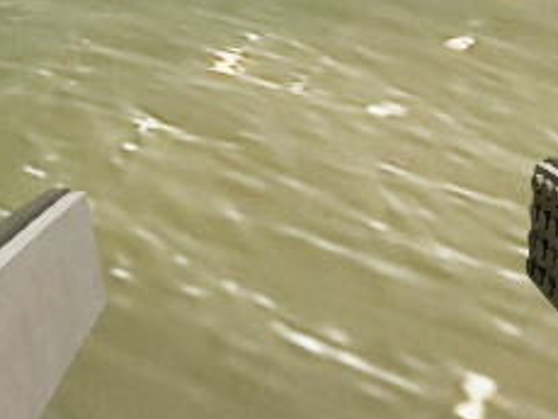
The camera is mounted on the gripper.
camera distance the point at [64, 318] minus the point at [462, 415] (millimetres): -61
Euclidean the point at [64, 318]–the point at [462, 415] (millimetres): 105
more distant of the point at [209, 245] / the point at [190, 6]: point at [190, 6]
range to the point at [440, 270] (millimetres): 179
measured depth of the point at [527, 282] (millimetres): 172
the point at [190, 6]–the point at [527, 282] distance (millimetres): 251
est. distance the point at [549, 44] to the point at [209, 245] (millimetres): 200
